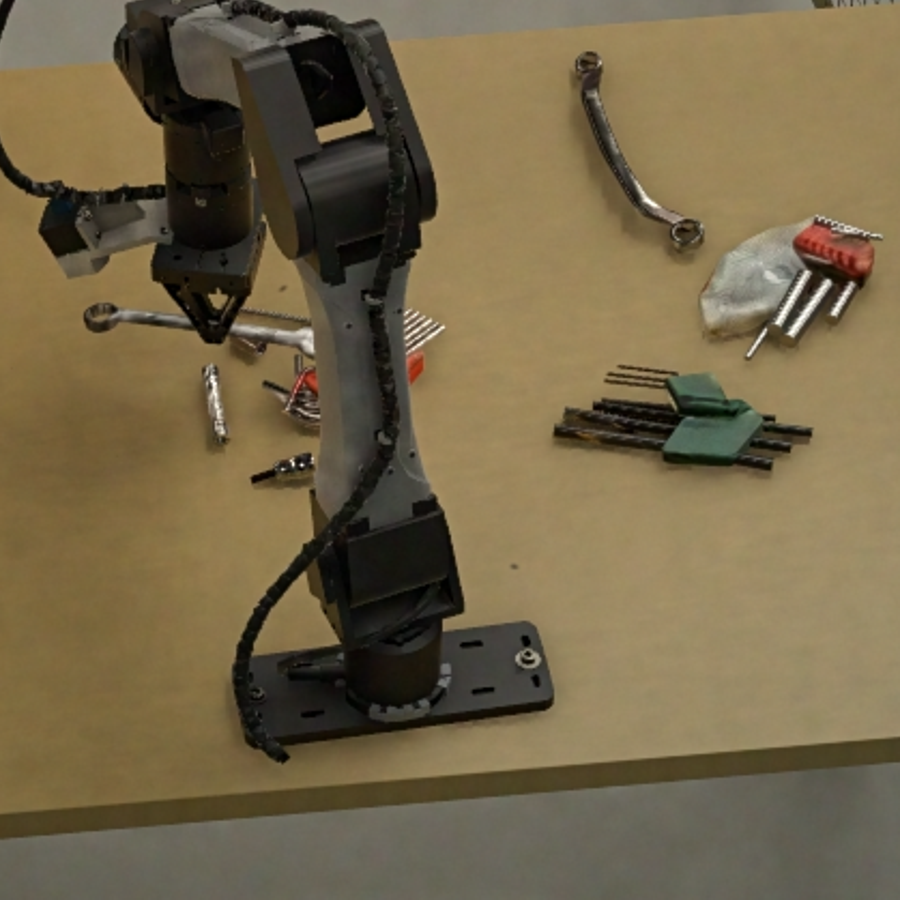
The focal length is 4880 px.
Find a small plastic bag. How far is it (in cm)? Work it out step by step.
Location: (748, 273)
Opposite edges: (723, 255), (786, 291)
Span in the image = √((786 - 723)² + (291 - 255)²) = 73 px
Actual span ≈ 5.3 cm
Depth = focal length · actual span / span in the image = 4880 · 5.3 / 73 = 354.3 cm
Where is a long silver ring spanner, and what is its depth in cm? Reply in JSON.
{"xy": [591, 91], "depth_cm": 350.4}
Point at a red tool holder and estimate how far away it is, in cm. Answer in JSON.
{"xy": [849, 252], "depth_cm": 336.6}
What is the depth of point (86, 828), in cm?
305.9
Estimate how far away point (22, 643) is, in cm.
314.5
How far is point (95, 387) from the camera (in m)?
3.315
